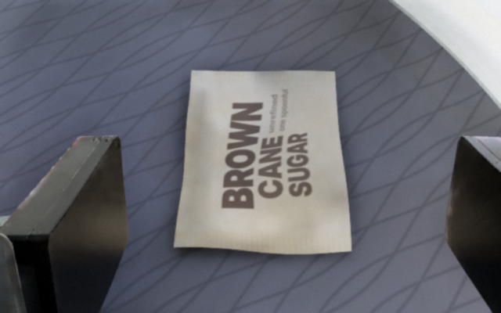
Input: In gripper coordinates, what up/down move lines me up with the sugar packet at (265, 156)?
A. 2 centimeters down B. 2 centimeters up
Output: A
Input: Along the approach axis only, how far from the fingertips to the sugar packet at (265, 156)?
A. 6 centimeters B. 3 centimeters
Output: A
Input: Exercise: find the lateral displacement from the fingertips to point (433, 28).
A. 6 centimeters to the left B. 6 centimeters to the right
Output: B
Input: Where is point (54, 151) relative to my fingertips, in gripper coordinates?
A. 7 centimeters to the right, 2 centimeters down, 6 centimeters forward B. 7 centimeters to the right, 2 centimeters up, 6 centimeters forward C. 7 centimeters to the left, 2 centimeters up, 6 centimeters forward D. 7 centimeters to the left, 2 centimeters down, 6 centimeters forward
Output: D
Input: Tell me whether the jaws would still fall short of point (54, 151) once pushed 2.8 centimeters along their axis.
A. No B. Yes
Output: B
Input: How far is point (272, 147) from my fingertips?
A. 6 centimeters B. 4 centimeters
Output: A
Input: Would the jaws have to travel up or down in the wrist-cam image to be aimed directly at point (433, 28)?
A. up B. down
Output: A
